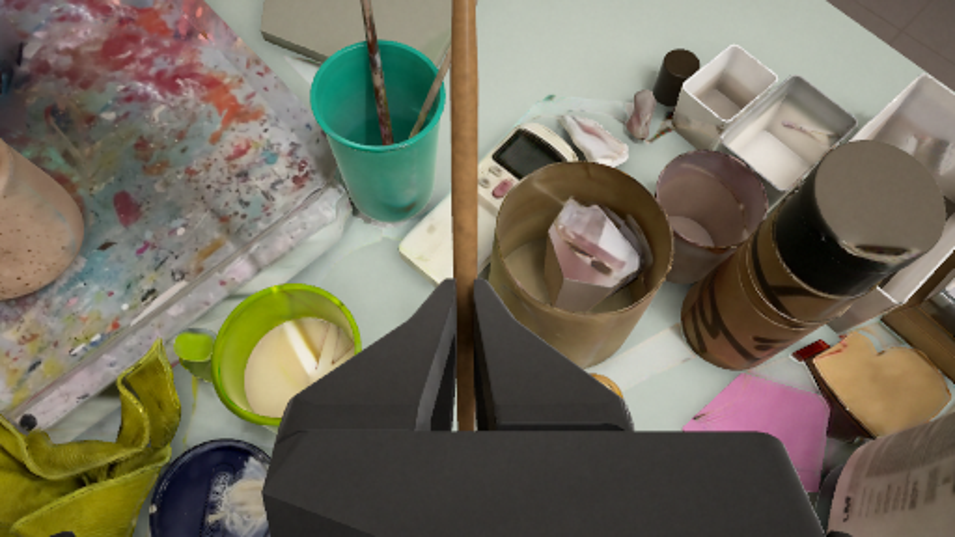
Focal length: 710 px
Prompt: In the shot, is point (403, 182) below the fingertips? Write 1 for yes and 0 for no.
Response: 0.

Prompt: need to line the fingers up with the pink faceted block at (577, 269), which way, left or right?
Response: Right.

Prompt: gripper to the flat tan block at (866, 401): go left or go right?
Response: Right.

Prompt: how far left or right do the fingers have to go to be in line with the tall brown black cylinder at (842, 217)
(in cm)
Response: Right by 17.6 cm.

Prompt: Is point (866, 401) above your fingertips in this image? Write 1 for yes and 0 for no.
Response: 0.

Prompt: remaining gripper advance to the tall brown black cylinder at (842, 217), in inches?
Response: 6.0 in.

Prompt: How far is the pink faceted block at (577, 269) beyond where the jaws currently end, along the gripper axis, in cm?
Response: 25.9 cm.

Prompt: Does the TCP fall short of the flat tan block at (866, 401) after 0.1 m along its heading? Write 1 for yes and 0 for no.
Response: 1

